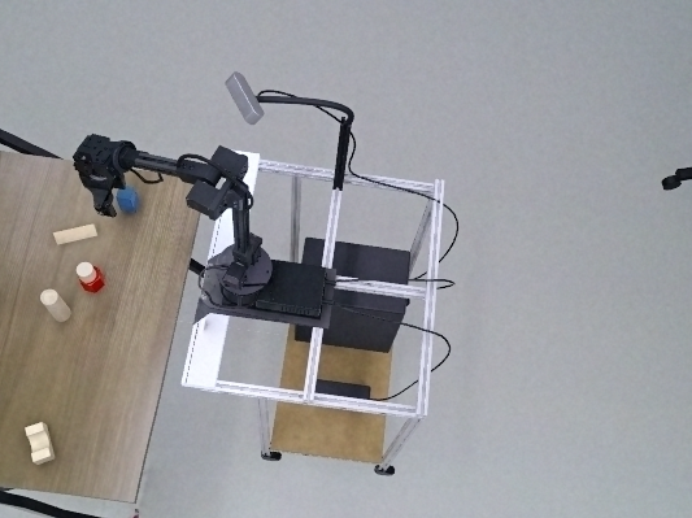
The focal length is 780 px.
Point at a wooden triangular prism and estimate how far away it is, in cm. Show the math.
Position in the image: (82, 231)
Endpoints: (55, 238), (95, 229)
Apparent size = sqrt((95 - 55)^2 + (238 - 229)^2) = 41 px
Physical size ≈ 7.6 cm
Depth = focal length * physical size / apparent size = 780 * 7.6 / 41 = 144.6 cm
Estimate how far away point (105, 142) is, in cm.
123.9
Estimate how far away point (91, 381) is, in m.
1.39
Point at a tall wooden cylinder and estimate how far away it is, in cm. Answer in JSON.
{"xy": [51, 296], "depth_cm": 134.8}
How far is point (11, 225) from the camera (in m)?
1.49
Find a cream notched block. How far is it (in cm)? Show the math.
Position in the image: (42, 434)
Endpoints: (35, 424), (44, 462)
Apparent size = sqrt((44 - 35)^2 + (462 - 424)^2) = 39 px
Physical size ≈ 6.5 cm
Depth = focal length * physical size / apparent size = 780 * 6.5 / 39 = 130.0 cm
